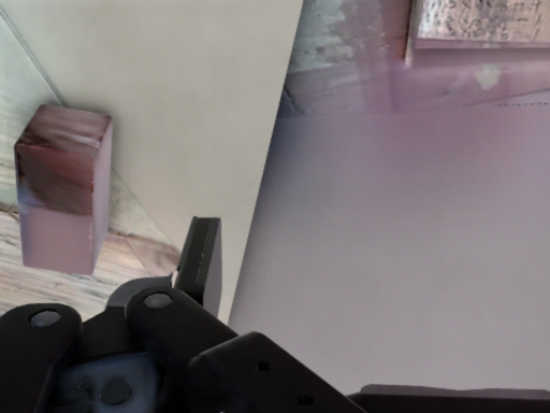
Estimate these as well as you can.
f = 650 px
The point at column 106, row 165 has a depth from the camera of 41.2 cm.
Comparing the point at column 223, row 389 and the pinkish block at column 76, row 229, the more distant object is the pinkish block at column 76, row 229.
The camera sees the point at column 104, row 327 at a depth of 11.7 cm.
